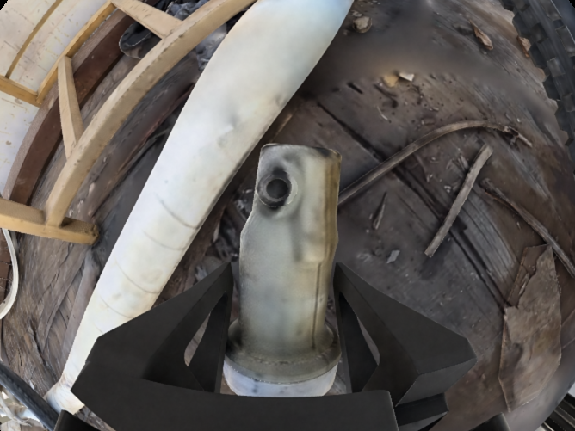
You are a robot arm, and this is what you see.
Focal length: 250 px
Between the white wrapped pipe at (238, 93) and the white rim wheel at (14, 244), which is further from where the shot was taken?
white rim wheel
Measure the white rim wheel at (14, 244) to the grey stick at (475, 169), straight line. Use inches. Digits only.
28.5
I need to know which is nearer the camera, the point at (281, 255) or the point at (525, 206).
point at (281, 255)
